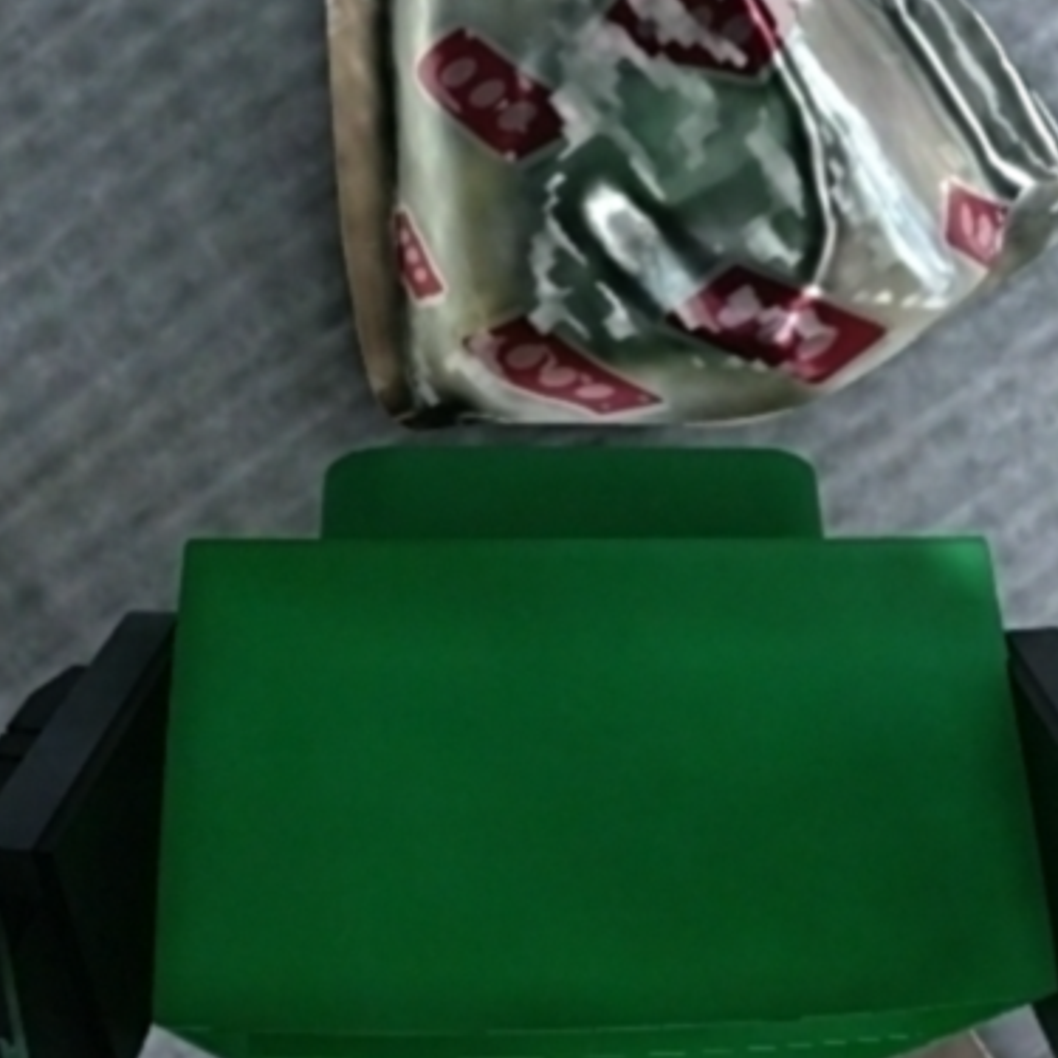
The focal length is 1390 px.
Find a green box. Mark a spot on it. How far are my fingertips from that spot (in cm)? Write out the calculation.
Where the fingertips would meet: at (595, 714), depth ≈ 11.9 cm
Green box: at (450, 684), depth ≈ 9.9 cm
Ahead = object depth - fingertip depth = 9.9 - 11.9 = -2.0 cm
Right of the fingertips ≈ -0.9 cm
Down from the fingertips ≈ -0.6 cm
Straight-line distance = √(ahead² + right² + down²) = √((-2.0)² + (-0.9)² + (-0.6)²) = 2.3 cm
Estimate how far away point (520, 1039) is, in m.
0.114
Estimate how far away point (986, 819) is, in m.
0.098
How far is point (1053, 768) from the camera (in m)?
0.095
